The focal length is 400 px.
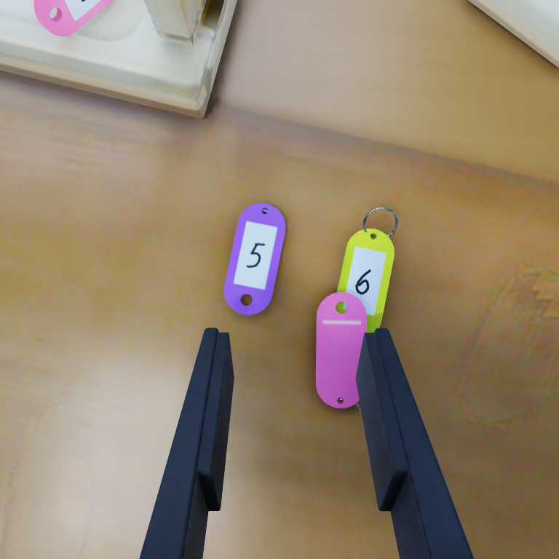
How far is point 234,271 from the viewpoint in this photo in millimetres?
175

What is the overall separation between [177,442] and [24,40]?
0.174 m

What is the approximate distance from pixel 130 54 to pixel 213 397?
0.145m

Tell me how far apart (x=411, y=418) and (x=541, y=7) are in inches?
7.26

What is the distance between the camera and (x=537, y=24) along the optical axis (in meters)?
0.173

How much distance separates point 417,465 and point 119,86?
0.574 feet

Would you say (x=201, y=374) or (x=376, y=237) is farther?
(x=376, y=237)

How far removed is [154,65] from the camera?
165 millimetres

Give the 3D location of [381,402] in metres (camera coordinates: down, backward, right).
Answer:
(0.030, -0.100, 0.025)

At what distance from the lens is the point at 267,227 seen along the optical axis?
6.96 inches

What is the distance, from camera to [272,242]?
0.578ft

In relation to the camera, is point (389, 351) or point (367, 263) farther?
point (367, 263)

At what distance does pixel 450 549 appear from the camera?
0.245ft

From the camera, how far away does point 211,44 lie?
6.53 inches

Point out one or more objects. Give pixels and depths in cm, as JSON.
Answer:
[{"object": "yellow key tag", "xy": [372, 256], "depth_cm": 17.6}, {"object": "purple key tag", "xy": [266, 249], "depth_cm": 17.6}, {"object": "pink key tag", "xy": [340, 383], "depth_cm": 17.1}]

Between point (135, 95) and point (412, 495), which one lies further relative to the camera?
point (135, 95)

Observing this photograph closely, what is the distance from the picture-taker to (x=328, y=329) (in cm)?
17.1

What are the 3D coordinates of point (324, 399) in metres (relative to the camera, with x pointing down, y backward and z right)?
(0.051, -0.172, 0.019)
